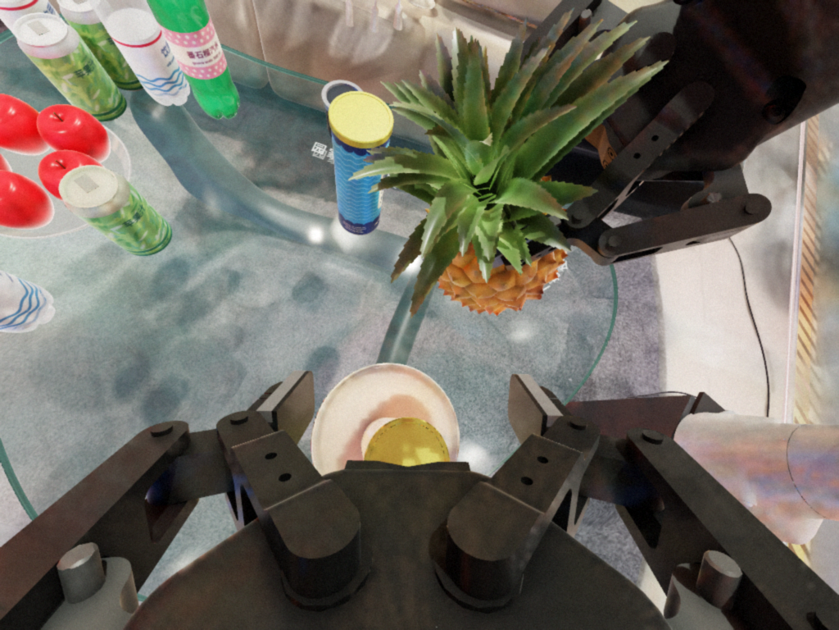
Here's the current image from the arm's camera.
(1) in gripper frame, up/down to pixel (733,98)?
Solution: 12.0cm up
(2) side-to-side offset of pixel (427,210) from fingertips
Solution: 0.9cm to the right
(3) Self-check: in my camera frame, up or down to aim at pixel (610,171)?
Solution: up
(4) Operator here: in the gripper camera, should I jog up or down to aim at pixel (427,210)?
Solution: up
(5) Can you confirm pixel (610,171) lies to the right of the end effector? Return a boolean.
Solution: true
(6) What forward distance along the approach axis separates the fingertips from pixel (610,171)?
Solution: 1.2cm
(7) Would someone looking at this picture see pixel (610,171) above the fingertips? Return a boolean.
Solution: true
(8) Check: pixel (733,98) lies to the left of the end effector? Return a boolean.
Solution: false
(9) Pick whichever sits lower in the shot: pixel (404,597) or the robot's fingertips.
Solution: pixel (404,597)
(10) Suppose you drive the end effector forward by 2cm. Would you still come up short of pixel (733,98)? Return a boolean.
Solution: false
